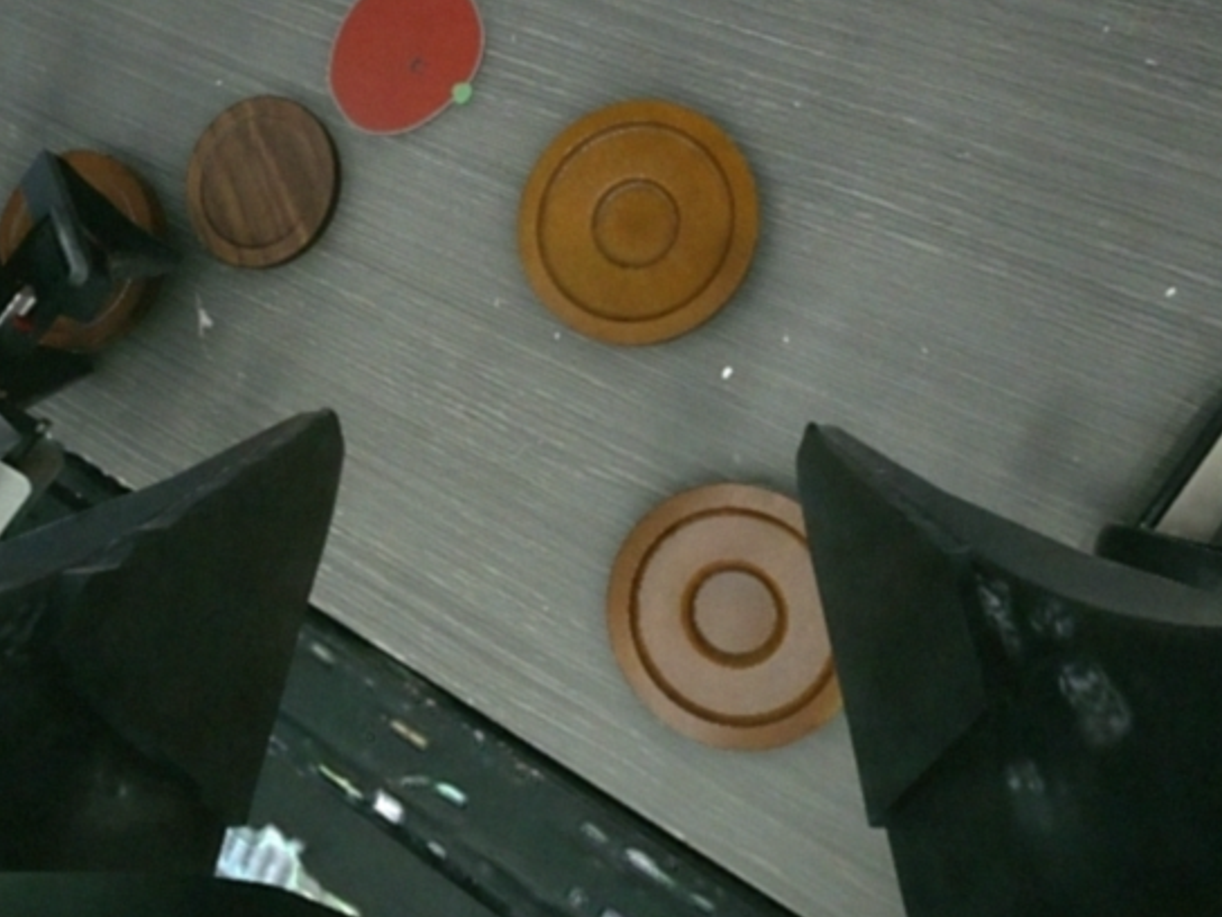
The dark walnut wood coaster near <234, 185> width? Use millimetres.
91 mm
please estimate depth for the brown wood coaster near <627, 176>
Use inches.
14.6 in
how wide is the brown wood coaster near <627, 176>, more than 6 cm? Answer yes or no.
yes
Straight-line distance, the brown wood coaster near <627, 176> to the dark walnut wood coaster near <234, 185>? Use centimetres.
21.1 cm
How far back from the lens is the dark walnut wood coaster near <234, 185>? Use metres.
0.428 m
